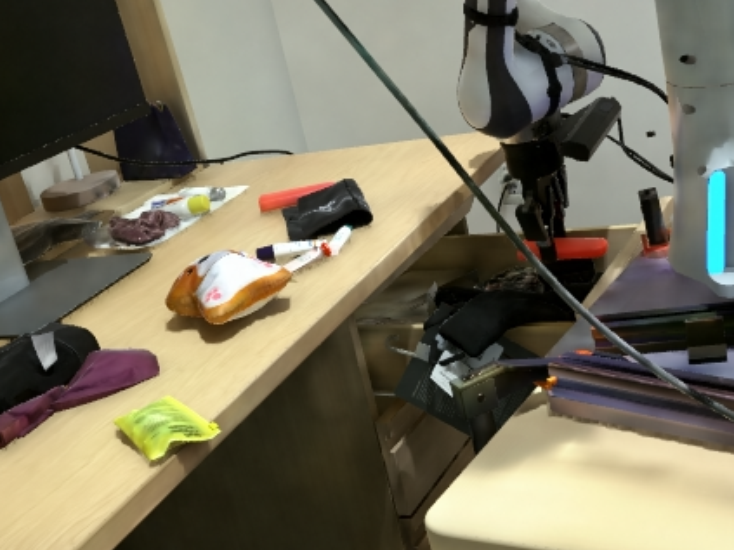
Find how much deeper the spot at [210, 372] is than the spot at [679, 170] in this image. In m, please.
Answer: 0.19m
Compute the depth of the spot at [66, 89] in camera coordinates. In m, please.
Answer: 1.37m
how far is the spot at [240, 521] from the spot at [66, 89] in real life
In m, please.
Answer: 0.65m
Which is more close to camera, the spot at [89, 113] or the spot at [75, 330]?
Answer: The spot at [75, 330]
